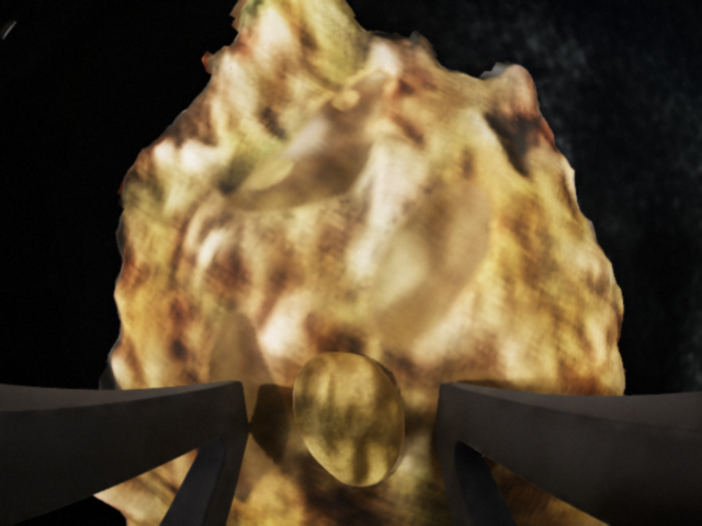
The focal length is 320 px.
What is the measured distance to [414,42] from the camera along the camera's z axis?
0.270 ft

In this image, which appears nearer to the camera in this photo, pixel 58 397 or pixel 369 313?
pixel 58 397

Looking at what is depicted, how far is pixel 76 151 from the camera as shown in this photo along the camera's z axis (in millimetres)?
67

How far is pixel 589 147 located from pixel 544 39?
0.04 metres

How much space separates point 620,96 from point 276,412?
0.480 ft

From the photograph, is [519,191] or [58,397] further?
[519,191]

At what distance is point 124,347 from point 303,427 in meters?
0.06

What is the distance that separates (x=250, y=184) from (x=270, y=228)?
1.4cm

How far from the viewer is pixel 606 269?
0.245 feet

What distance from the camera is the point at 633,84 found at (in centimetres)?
7.0

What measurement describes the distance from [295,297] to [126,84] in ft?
0.27

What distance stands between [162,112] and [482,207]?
0.09 meters

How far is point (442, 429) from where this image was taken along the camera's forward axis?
0.06 meters

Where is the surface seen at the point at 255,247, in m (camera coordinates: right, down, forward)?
(-0.023, -0.004, 0.075)

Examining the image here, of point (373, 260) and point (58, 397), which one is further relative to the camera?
point (373, 260)

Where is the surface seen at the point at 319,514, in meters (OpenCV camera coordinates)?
(-0.008, 0.064, 0.065)

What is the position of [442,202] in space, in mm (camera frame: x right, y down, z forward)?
(23, -15, 77)

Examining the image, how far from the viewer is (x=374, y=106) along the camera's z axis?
0.08 meters

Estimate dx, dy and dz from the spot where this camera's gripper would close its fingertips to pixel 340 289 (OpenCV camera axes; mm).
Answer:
(0, -27, 8)

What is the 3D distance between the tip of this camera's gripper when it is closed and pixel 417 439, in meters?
0.02

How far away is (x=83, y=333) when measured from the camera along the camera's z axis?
0.237 feet

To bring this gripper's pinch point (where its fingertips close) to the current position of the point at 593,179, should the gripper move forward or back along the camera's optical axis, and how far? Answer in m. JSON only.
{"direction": "forward", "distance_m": 0.020}

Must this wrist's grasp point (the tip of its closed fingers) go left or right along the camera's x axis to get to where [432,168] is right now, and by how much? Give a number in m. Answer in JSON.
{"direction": "right", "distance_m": 0.023}

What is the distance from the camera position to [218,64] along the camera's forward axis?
0.248ft

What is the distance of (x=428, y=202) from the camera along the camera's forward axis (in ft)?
0.25
